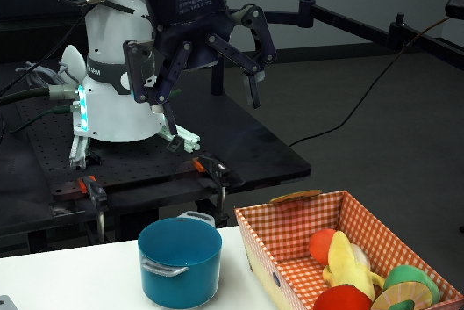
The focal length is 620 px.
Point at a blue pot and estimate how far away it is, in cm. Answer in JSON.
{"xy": [167, 279], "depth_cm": 79.5}
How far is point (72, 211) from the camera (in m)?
0.971
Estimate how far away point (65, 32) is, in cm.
163.0
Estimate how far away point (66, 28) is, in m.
1.626
